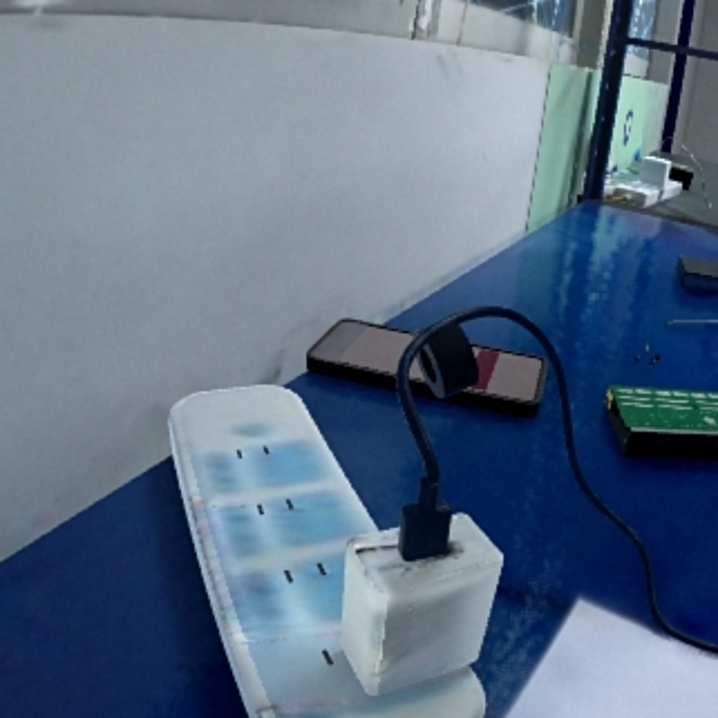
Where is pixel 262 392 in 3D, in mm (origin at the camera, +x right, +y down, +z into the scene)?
(-55, 20, 369)

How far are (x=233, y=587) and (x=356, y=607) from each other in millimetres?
69

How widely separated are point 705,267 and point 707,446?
39.6cm

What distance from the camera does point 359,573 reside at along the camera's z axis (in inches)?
7.23

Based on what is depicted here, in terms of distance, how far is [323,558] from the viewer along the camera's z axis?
25.6cm

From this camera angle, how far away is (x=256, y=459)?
1.025ft

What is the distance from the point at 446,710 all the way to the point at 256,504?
12.6 centimetres

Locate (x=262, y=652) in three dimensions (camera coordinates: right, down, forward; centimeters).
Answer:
(-3.7, 10.2, 21.2)

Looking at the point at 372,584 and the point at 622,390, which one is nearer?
the point at 372,584

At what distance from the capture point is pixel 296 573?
0.247 metres

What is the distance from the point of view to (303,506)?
0.931 ft

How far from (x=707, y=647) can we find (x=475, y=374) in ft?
0.564

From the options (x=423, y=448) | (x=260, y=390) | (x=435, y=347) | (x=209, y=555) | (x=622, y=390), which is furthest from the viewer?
(x=622, y=390)

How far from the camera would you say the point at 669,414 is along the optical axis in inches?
15.31

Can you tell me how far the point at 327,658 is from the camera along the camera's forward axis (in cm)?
21.5

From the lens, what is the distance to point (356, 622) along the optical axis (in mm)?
192

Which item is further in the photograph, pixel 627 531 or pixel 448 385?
pixel 627 531

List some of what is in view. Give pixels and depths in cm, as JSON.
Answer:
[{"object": "electronic component", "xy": [681, 430], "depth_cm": 36.3}, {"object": "white charger plug", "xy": [410, 575], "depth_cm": 17.8}, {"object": "white power strip", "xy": [278, 613], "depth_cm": 22.8}, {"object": "black cable", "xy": [443, 363], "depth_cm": 19.2}]
